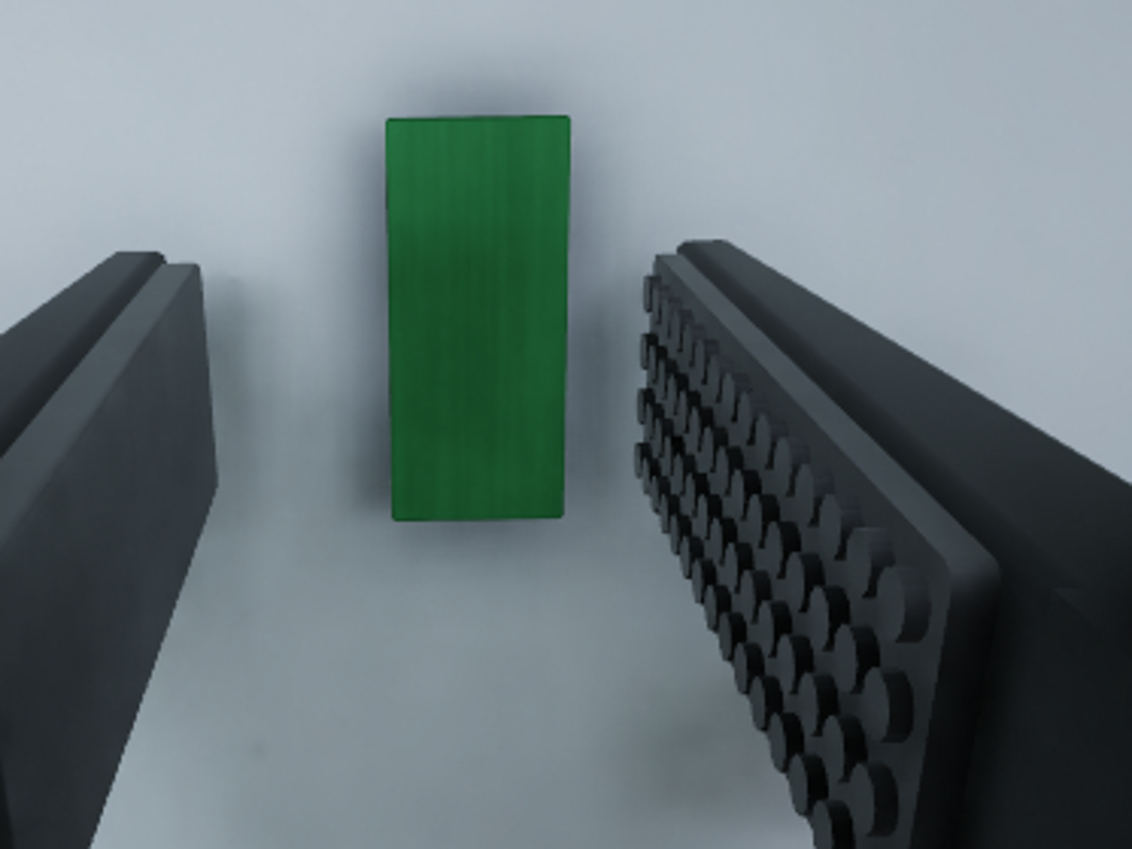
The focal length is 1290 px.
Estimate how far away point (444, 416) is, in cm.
13.9
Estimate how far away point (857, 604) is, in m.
0.06
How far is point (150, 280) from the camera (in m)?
0.10
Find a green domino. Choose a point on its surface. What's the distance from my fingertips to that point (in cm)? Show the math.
Where the fingertips would meet: at (422, 373), depth ~ 11.1 cm
Green domino: at (465, 316), depth ~ 13.6 cm
Ahead = object depth - fingertip depth = 13.6 - 11.1 = 2.5 cm
Right of the fingertips ~ 0.5 cm
Down from the fingertips ~ -0.9 cm
Total distance = sqrt(ahead**2 + right**2 + down**2) = sqrt(2.5**2 + 0.5**2 + (-0.9)**2) = 2.7 cm
